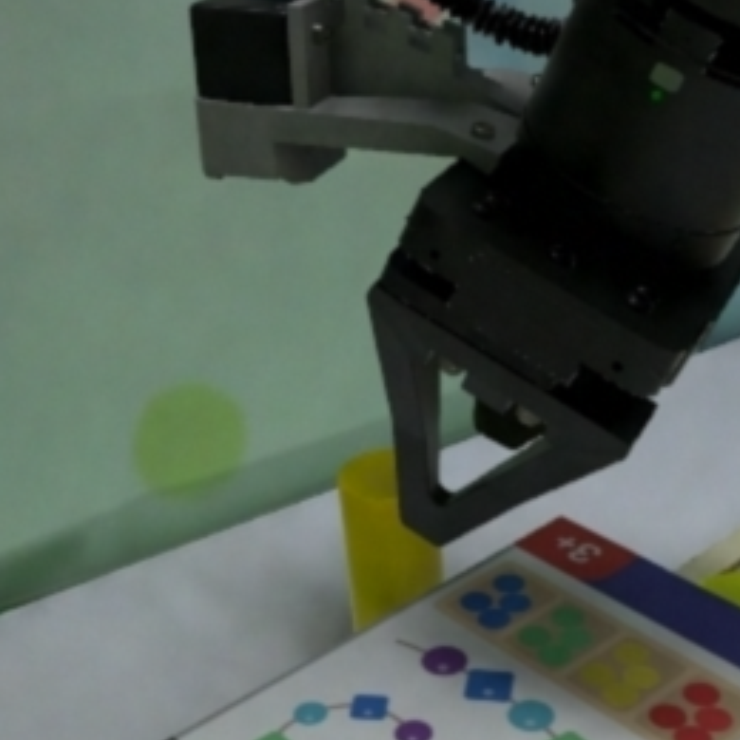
**Compare the depth of the surface at <155, 186> and the surface at <448, 627>; which is closer to the camera? Reply in plain English.**
It looks like the surface at <448, 627> is nearer.

**what depth is the surface at <573, 641> at
Report lengths in centimeters. A rough figure will do. Reply in plain English.**
Depth: 37 centimeters.

**how far the surface at <579, 152> from the surface at <209, 564>
Report lengths in centimeters. A rough figure will do. Reply in plain English.**
I get 23 centimeters.

**Checking: how far is the surface at <579, 152> from my camera right now? Report lengths in centimeters. A rough figure will do. Reply in plain English.**
The depth is 30 centimeters.

**Give me the depth of the surface at <209, 564>. Report lengths in centimeters. A rough figure will do. Reply in plain English.**
Depth: 48 centimeters.

**How far is the surface at <15, 303> from where the picture was taken? Report lengths in centimeters. A rough figure will do. Reply in plain English.**
I'd say 44 centimeters.

